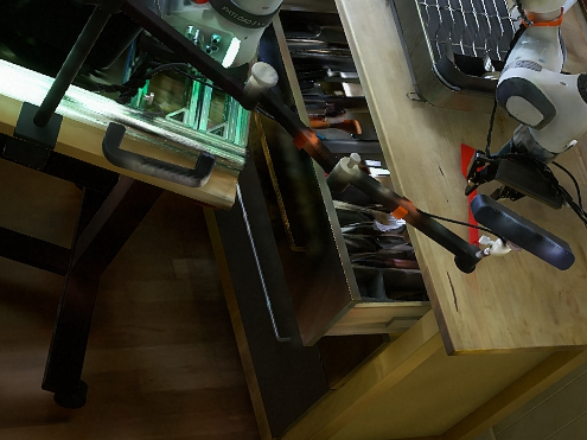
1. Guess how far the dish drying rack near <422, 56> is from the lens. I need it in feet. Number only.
8.8
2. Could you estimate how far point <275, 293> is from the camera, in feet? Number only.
10.2
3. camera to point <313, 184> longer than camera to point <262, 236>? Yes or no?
No.
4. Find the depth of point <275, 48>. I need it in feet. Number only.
9.0
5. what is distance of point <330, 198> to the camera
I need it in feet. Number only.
8.5
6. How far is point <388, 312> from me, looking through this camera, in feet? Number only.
8.6
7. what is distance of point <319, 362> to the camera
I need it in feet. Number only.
9.7
